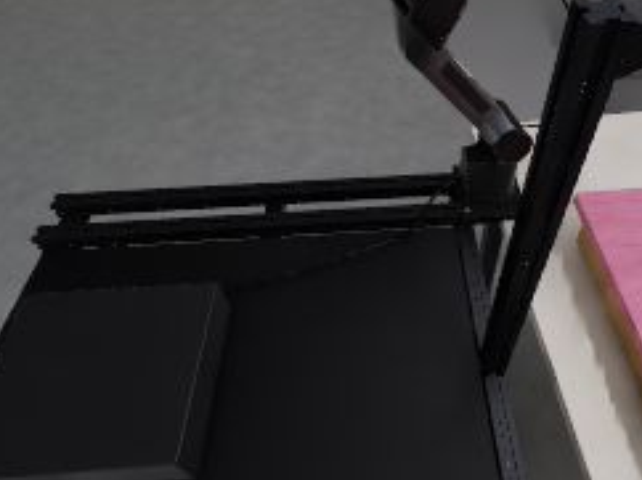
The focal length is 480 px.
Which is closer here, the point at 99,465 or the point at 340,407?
the point at 99,465

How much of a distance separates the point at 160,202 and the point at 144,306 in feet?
0.816

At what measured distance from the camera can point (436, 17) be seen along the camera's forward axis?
482mm

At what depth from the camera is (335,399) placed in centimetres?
67.3

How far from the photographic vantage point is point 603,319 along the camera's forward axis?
26.22 inches

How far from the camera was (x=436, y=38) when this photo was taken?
0.504 metres

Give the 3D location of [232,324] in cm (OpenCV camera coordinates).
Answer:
(-11.9, 11.8, 76.5)

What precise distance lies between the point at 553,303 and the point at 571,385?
124 mm

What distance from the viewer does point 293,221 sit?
83.5cm

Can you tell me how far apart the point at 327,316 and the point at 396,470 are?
22.9 cm

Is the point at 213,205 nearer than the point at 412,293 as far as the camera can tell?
No

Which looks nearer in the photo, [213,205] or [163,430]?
[163,430]

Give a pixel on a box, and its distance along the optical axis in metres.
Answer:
[75, 396], 0.662 metres

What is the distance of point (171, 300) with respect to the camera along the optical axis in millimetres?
722

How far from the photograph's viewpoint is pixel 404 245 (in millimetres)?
800

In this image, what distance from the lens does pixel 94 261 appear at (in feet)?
2.877

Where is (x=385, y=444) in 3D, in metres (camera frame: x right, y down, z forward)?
(0.090, 0.250, 0.628)

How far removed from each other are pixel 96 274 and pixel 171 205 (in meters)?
0.159
